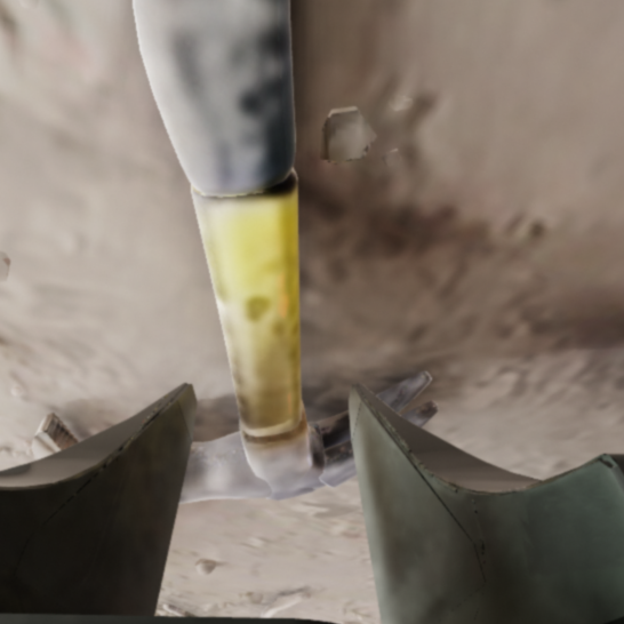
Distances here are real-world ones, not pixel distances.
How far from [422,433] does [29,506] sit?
0.241 feet

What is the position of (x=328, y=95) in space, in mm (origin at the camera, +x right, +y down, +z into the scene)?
(3, -44, 94)

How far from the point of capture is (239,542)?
0.969ft

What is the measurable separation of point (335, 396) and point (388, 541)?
7.3 cm

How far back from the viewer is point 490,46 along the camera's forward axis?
89 millimetres

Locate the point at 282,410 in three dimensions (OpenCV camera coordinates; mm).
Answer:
(-9, 30, 137)

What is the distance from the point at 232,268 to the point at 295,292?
0.018 m

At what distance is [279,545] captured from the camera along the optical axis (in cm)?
29.9

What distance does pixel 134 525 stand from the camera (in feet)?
0.314

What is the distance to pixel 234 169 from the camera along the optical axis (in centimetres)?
8.3

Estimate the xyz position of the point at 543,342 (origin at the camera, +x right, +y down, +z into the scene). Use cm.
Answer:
(7.3, 1.0, 15.1)

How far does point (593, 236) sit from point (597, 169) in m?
0.020

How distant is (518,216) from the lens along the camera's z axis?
11.6 centimetres

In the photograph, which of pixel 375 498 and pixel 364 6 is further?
pixel 375 498

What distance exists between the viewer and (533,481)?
0.071 m

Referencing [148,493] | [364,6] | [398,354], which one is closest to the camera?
[364,6]

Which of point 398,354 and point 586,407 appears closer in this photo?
point 398,354

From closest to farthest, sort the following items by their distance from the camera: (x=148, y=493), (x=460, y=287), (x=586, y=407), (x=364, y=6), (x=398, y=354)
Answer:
(x=364, y=6)
(x=148, y=493)
(x=460, y=287)
(x=398, y=354)
(x=586, y=407)

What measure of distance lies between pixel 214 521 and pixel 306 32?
262 millimetres

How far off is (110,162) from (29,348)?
0.085m

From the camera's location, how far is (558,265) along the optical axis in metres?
0.128

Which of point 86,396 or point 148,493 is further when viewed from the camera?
point 86,396

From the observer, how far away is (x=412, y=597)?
87 millimetres
